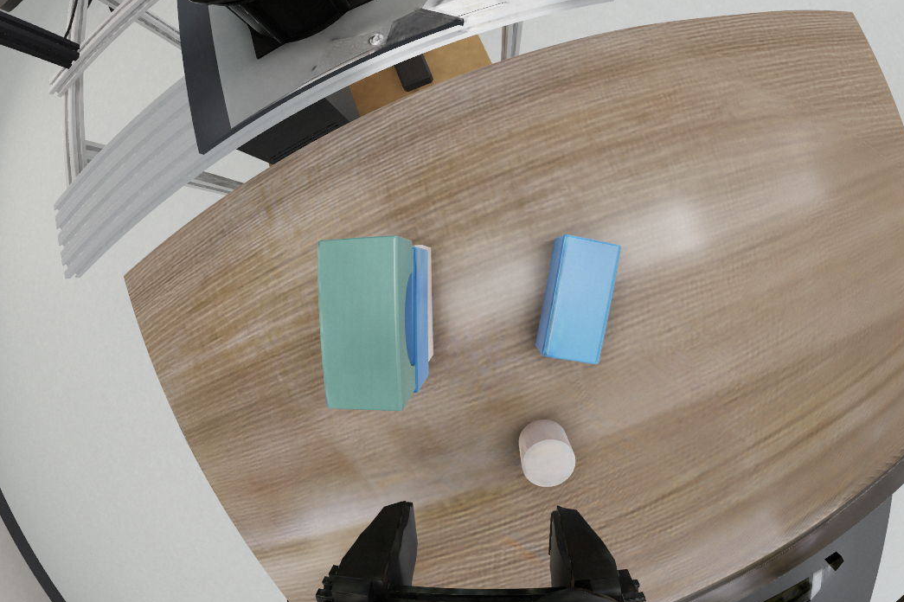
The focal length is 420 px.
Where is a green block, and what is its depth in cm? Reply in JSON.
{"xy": [375, 323], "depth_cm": 13.8}
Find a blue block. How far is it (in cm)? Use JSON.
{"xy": [580, 305], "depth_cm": 19.7}
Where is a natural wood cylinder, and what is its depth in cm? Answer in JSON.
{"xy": [554, 464], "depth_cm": 21.0}
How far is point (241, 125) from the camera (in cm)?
21.0
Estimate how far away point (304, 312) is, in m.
0.228
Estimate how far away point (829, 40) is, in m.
0.190
